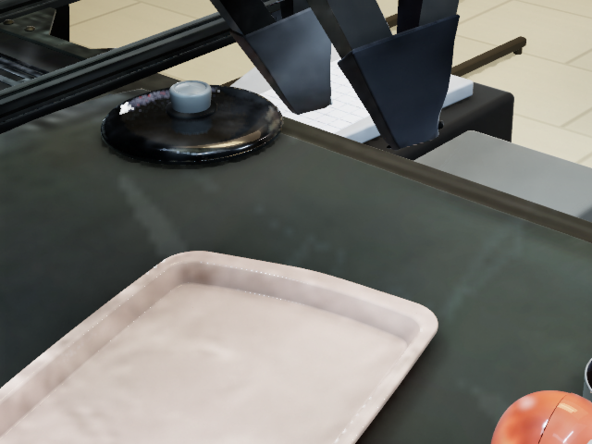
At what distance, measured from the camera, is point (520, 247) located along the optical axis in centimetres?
68.4

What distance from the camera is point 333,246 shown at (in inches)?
27.10

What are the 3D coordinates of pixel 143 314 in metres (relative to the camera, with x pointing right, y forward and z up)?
(-0.074, 0.626, -0.045)

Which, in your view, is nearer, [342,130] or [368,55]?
[368,55]

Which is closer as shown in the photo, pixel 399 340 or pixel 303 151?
pixel 399 340

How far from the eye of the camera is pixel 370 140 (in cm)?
141.4

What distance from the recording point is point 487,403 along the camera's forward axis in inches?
22.18

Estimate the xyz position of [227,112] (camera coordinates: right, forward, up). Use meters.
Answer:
(-0.043, 0.815, 0.069)

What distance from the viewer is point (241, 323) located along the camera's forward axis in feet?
2.03

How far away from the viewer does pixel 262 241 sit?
0.69 meters

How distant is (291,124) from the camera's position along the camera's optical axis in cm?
83.2

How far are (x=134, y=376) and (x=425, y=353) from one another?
0.13 meters

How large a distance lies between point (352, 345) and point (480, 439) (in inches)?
3.34

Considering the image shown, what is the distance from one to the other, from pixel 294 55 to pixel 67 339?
10.91 inches

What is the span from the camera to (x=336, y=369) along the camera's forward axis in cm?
58.3

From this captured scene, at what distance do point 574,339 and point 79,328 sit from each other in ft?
0.76

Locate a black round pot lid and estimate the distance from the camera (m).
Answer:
(151, 119), 0.807 m

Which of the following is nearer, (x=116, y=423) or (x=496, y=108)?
(x=116, y=423)
